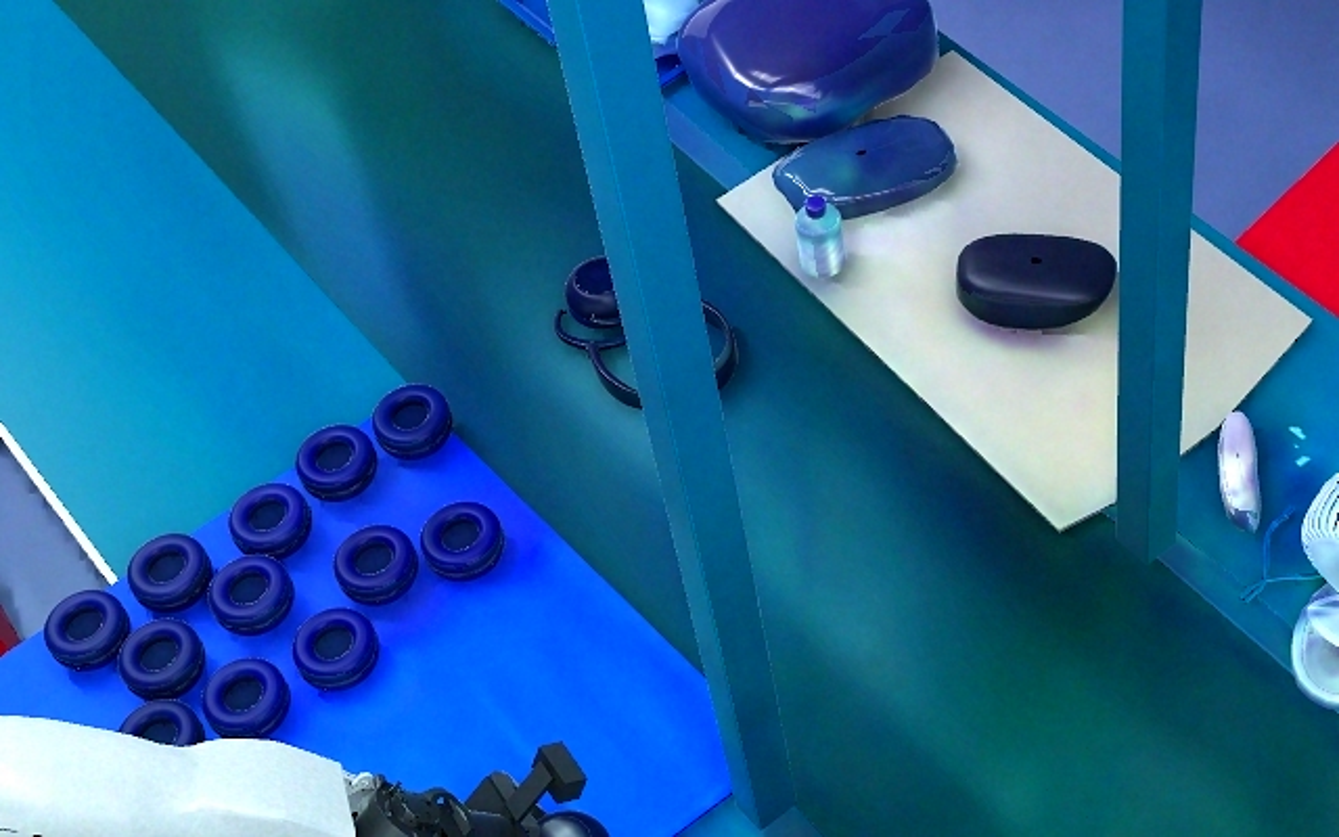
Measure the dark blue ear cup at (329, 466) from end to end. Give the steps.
Real size ≈ 7.8 cm
Edges: (301, 481), (371, 445)
Size in the image = √((371 - 301)² + (481 - 445)²) = 79 px
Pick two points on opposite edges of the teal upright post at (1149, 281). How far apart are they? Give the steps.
Real size ≈ 5.4 cm
Edges: (1119, 281), (1187, 282)
Size in the image = √((1187 - 1119)² + (282 - 281)²) = 68 px
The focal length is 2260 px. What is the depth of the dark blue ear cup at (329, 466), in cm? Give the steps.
Depth = focal length × real size / size in the image = 2260 × 7.8 / 79 = 223.1 cm
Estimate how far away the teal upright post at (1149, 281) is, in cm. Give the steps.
Depth = focal length × real size / size in the image = 2260 × 5.4 / 68 = 179.5 cm
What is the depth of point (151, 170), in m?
2.635
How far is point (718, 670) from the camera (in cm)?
179.0
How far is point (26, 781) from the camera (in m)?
1.581
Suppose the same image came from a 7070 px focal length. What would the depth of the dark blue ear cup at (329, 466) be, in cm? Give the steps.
Depth = focal length × real size / size in the image = 7070 × 7.8 / 79 = 698.1 cm
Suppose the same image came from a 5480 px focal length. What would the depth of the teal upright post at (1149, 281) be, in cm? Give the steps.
Depth = focal length × real size / size in the image = 5480 × 5.4 / 68 = 435.2 cm
